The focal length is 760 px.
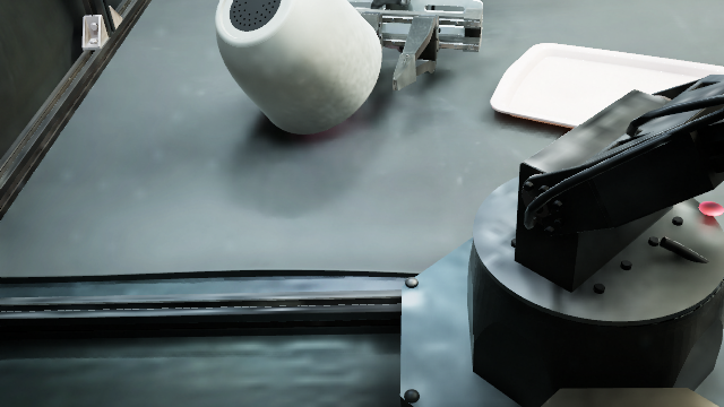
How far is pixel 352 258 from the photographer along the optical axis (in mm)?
528

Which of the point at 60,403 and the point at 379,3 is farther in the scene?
the point at 379,3

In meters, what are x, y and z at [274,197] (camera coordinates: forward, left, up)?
(0.598, 0.069, 0.005)

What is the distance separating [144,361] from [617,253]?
28.8 centimetres

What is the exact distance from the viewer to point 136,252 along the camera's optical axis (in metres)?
0.552

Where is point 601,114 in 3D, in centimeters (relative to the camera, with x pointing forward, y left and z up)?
(36.0, -11.4, 4.2)

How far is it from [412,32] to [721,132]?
42.4 centimetres

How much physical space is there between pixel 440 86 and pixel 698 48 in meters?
0.264

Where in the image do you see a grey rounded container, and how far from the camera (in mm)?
(295, 84), 601 mm

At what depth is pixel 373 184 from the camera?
0.602 m

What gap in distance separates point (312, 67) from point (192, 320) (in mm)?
228

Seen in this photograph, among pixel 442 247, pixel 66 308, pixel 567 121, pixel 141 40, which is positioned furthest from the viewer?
pixel 141 40

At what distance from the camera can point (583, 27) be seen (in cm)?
80.8

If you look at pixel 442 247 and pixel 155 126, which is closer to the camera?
pixel 442 247

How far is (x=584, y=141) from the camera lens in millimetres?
342

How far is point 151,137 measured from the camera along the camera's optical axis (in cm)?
68.6

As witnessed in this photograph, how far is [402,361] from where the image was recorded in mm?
419

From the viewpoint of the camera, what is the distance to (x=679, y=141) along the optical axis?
0.288 metres
